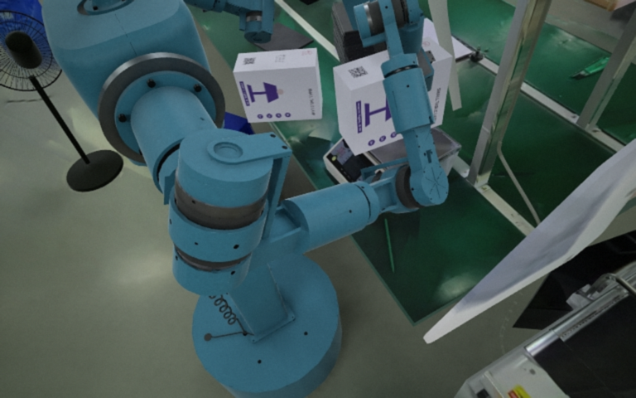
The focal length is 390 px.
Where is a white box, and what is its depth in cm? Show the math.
Location: (278, 74)
Edge pixels: (238, 89), (320, 83)
Size in pixels = √((320 - 238)² + (89 - 83)²) = 82 px
Real size ≈ 27.9 cm
Depth = focal length · real size / size in pixels = 390 · 27.9 / 82 = 132.7 cm
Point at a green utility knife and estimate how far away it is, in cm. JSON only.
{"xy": [599, 63], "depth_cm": 144.4}
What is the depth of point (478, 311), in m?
0.425
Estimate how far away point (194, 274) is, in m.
0.446
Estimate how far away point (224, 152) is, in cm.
39.7
